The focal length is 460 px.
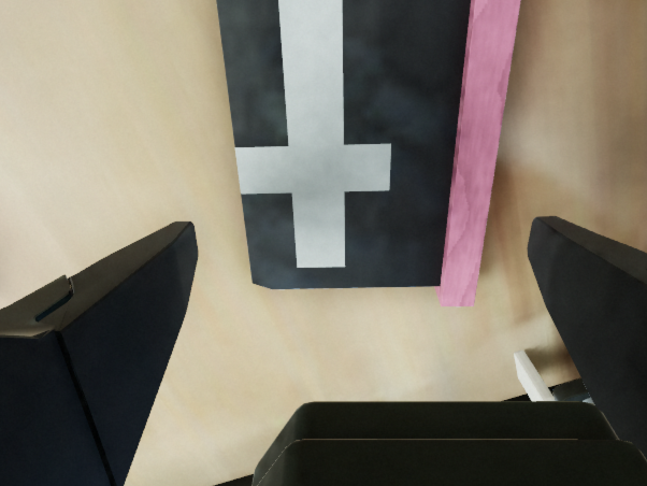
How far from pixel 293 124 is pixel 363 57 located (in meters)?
0.023

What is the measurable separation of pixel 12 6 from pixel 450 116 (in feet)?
0.339

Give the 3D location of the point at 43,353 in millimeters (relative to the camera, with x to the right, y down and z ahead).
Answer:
(-37, 14, 61)

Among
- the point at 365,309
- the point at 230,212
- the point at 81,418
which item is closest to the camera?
the point at 81,418

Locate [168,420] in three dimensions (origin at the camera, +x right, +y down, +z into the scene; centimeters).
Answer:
(-5.6, 6.4, 17.1)

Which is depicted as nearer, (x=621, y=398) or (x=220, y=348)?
(x=621, y=398)

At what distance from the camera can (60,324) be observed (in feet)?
0.213

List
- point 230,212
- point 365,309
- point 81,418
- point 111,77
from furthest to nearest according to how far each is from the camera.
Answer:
point 365,309
point 230,212
point 111,77
point 81,418

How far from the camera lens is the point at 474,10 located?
0.096 m

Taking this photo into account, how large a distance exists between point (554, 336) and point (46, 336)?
0.158 metres

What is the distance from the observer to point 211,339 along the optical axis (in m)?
0.153

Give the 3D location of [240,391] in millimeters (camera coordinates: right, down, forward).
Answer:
(-30, 53, 166)

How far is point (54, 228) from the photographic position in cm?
12.8

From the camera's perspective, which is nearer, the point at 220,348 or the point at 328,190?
the point at 328,190

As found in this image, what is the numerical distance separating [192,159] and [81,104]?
0.096 ft

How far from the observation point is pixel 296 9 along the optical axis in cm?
9.9

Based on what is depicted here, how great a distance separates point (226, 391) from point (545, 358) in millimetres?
116

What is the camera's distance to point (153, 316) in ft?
0.293

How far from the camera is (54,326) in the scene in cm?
6.4

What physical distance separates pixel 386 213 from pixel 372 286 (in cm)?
2.5

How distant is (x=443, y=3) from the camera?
0.098 m

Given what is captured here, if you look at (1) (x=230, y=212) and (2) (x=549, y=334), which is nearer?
(1) (x=230, y=212)

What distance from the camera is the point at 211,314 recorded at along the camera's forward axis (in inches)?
5.81
